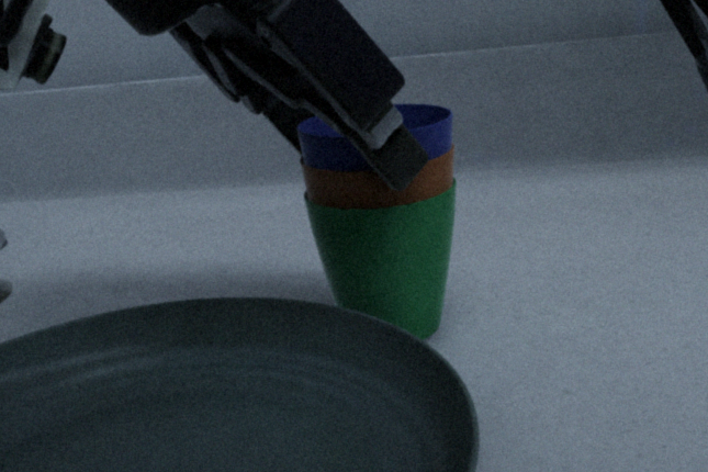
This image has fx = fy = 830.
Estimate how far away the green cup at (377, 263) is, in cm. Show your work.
Real span ≈ 6.3 cm
Opposite edges: (323, 269), (449, 257)
Span in the image = √((449 - 323)² + (269 - 257)²) = 127 px
Distance from the camera = focal length · real span / span in the image = 830 · 6.3 / 127 = 41.2 cm
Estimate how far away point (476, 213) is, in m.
0.618
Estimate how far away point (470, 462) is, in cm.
26.2
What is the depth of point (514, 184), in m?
0.678
